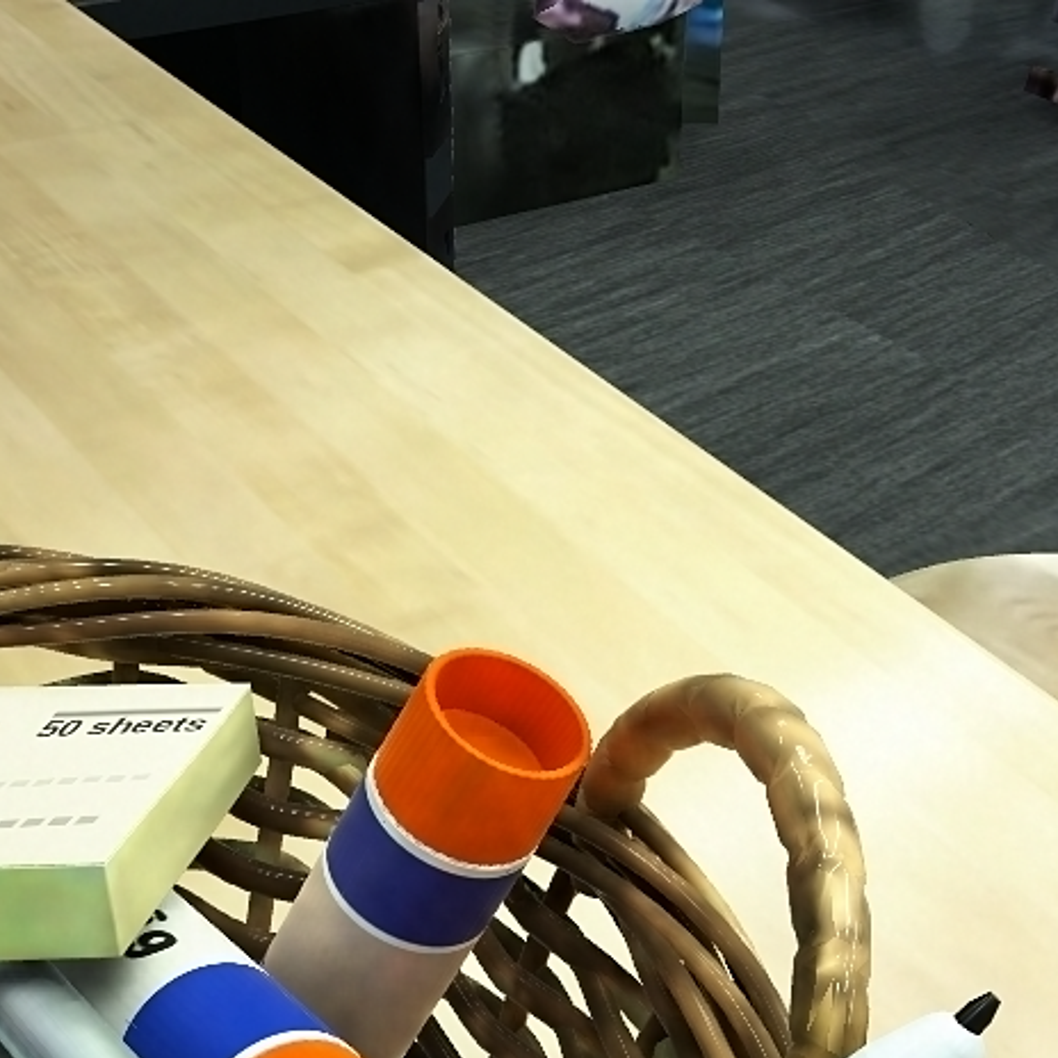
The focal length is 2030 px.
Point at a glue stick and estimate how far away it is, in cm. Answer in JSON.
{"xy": [479, 771], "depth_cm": 17.7}
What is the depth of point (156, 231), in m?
0.588
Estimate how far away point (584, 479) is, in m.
0.483
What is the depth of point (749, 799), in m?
0.387
